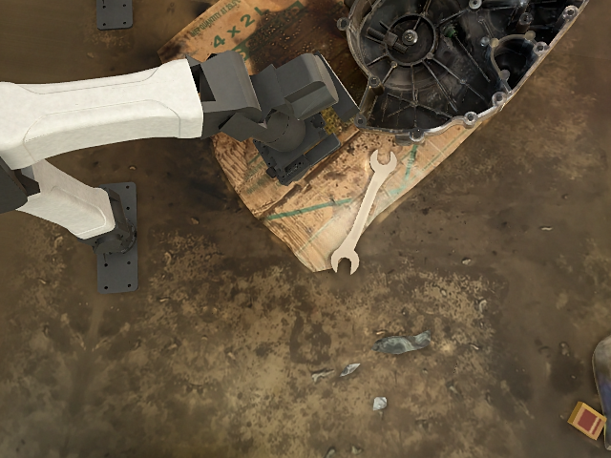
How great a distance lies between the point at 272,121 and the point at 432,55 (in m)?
0.46

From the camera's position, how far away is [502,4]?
0.77m

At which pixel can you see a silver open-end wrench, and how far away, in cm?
(383, 172), 83.7 cm

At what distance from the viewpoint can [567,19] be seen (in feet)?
2.31

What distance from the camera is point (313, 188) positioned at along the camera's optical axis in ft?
2.75

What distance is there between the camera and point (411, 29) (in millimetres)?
854

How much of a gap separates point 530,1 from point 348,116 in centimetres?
45.7

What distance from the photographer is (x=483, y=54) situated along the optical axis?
0.80 m

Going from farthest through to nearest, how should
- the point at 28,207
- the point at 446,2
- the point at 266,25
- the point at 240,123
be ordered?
the point at 266,25
the point at 446,2
the point at 28,207
the point at 240,123

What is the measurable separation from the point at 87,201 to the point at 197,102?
26.2cm

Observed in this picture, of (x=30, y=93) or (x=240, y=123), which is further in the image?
(x=240, y=123)

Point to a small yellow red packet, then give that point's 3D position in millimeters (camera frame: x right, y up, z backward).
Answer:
[581, 417], at (456, -311, -755)

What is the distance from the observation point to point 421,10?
0.84 meters

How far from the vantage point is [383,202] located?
0.83 meters

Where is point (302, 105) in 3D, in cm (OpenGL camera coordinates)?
(-0.4, 13.9, -51.4)

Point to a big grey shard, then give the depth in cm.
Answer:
(397, 345), 77.5 cm

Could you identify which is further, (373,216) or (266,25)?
(266,25)

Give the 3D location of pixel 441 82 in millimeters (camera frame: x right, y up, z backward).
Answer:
(243, 262, -818)

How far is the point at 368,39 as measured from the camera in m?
0.86

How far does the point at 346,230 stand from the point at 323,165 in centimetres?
12.9
